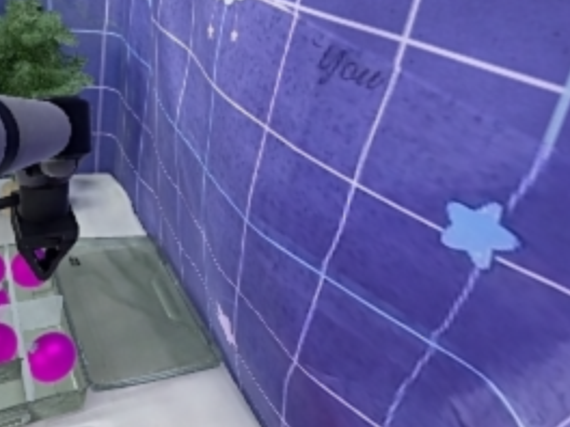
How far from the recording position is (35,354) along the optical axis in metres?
0.58

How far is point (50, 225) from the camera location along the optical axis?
55.6cm

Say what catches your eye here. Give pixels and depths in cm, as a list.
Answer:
- magenta ornament ball [48, 365]: 58.5 cm

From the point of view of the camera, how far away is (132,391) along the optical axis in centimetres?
65.0

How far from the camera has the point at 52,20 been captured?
67.5 cm
